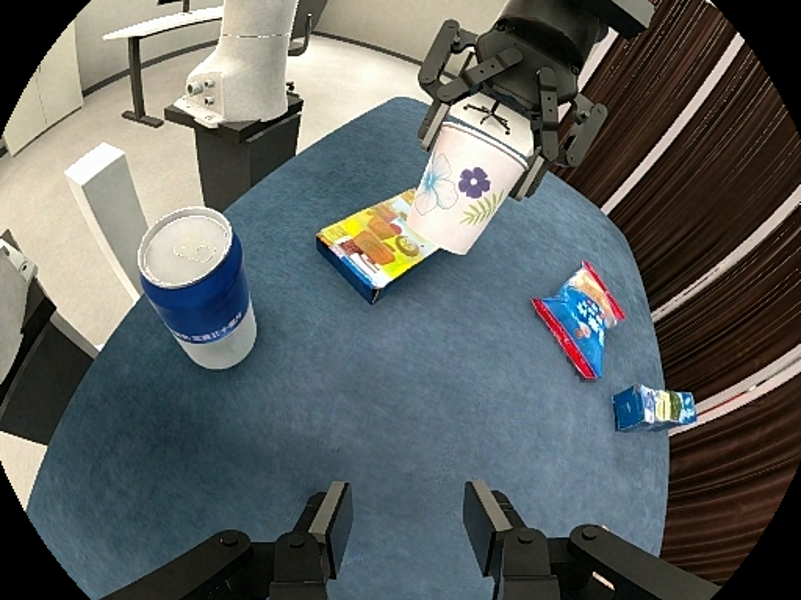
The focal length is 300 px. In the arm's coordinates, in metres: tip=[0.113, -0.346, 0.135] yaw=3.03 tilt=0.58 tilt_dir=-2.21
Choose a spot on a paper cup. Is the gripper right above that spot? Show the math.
Paper cup: at (460, 161)
Going straight down, the gripper lands at: (356, 490)
Offset right in the image ≈ 0.024 m
Offset up in the image ≈ 0.183 m
Image right, in the arm's axes = (cos(yaw), sin(yaw)) = (cos(3.03), sin(3.03)) = (-0.994, 0.111)
Image up, in the arm's axes = (-sin(yaw), cos(yaw)) = (-0.111, -0.994)
Move = offset right * image right + offset up * image up = 0.024 * (-0.994, 0.111) + 0.183 * (-0.111, -0.994) = (-0.044, -0.179) m
Target = tip + move = (0.113, -0.346) + (-0.044, -0.179) = (0.069, -0.525) m
Length of the move = sqrt((-0.044)^2 + (-0.179)^2) = 0.184 m
Lined up (within 0.02 m)? 0.184 >= 0.02, so no
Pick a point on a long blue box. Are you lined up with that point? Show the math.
Long blue box: at (659, 405)
Going straight down, the gripper lands at: (356, 490)
Offset right in the image ≈ 0.393 m
Offset up in the image ≈ 0.049 m
Image right, in the arm's axes = (cos(yaw), sin(yaw)) = (cos(3.03), sin(3.03)) = (-0.994, 0.111)
Image up, in the arm's axes = (-sin(yaw), cos(yaw)) = (-0.111, -0.994)
Move = offset right * image right + offset up * image up = 0.393 * (-0.994, 0.111) + 0.049 * (-0.111, -0.994) = (-0.396, -0.005) m
Target = tip + move = (0.113, -0.346) + (-0.396, -0.005) = (-0.283, -0.351) m
Length of the move = sqrt((-0.396)^2 + (-0.005)^2) = 0.396 m
Lined up (within 0.02 m)? 0.396 >= 0.02, so no
